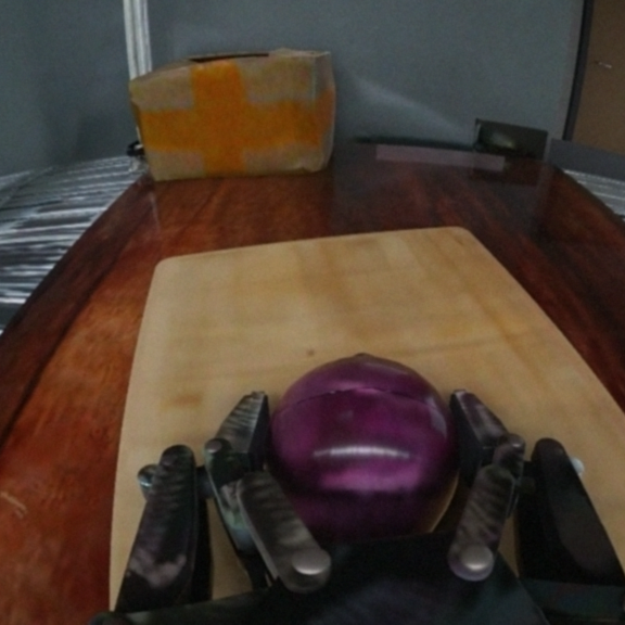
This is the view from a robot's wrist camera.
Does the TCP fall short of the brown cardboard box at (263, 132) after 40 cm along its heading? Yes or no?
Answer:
no
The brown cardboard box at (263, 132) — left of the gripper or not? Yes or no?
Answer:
yes
